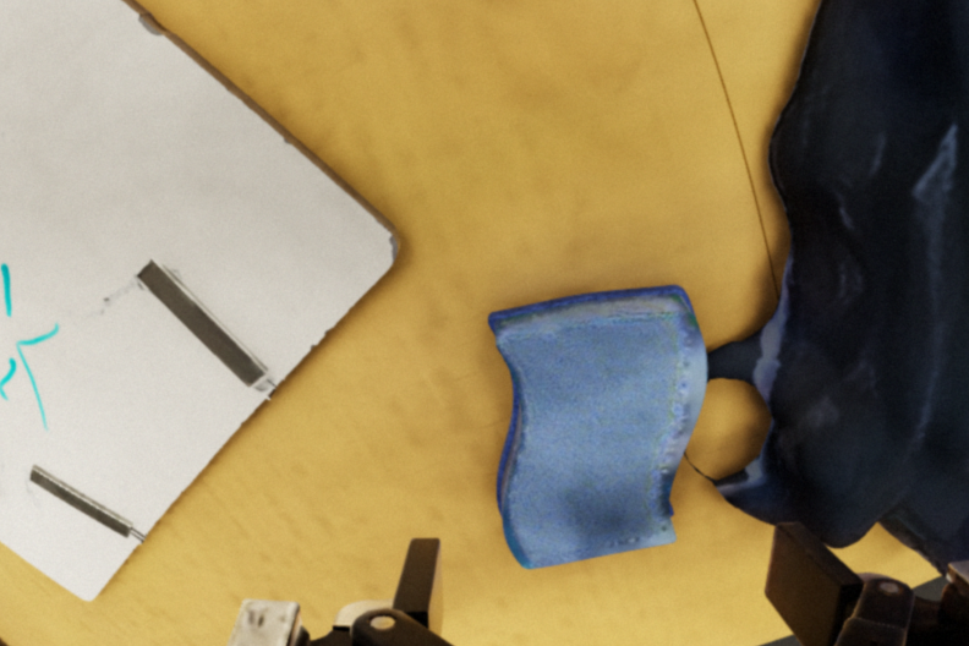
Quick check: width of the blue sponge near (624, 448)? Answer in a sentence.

The real-world width of the blue sponge near (624, 448) is close to 7.0 centimeters.

